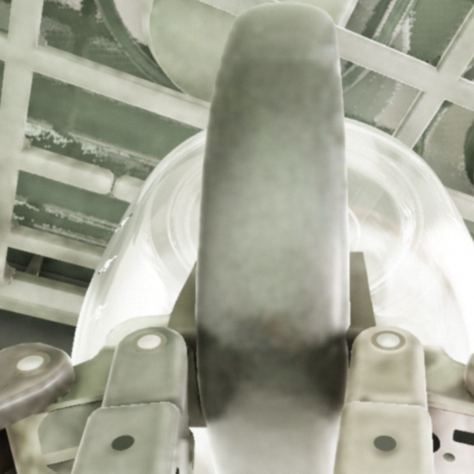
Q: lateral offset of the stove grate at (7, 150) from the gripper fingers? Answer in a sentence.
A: The side offset from the fingertips to the stove grate at (7, 150) works out to 11.8 cm to the left.
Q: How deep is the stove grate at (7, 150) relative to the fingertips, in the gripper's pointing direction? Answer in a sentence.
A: The gripper's remaining advance to be level with the stove grate at (7, 150) is 11.2 cm.
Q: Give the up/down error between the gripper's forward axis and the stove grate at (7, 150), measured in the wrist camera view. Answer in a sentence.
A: Viewed through the wrist-mounted camera, the stove grate at (7, 150) is displaced vertically from the gripper's boresight by 0.4 cm up.
